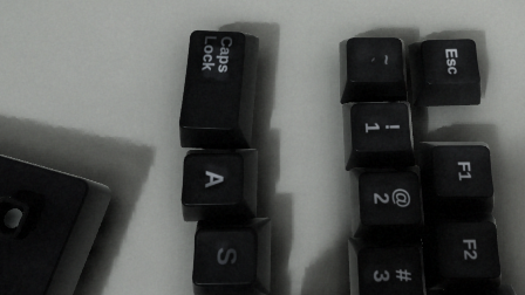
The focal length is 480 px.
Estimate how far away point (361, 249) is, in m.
0.110
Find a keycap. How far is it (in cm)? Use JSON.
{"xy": [369, 121], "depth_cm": 11.9}
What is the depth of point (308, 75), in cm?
13.7
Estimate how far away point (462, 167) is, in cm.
11.6
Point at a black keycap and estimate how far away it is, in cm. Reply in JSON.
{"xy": [230, 260], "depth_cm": 10.9}
